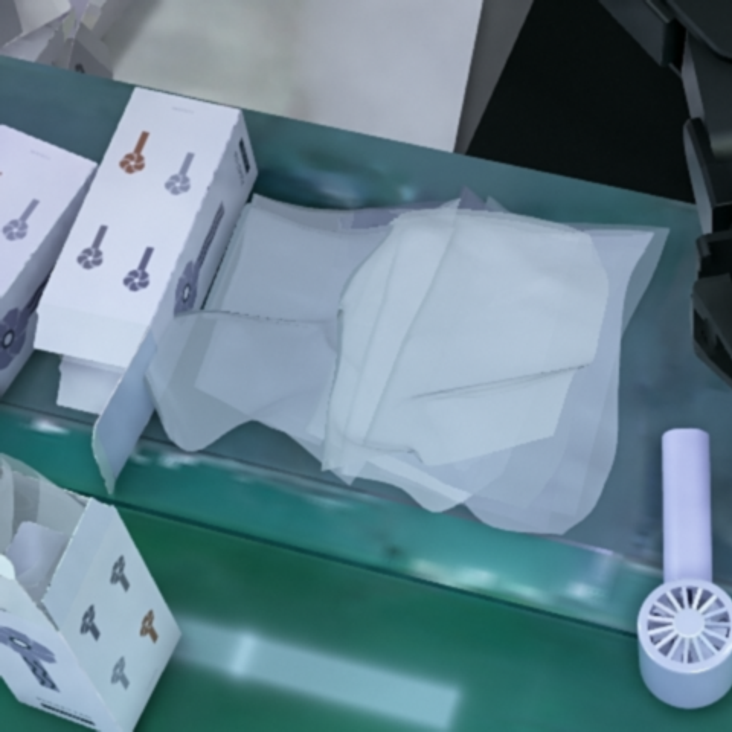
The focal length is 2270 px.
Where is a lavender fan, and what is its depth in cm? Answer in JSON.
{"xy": [696, 635], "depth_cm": 123.4}
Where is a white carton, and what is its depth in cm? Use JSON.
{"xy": [168, 253], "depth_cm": 135.8}
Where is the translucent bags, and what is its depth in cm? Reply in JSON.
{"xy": [432, 385], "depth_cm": 129.5}
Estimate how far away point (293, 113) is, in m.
2.408
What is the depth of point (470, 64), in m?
2.441
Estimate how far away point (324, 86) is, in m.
2.425
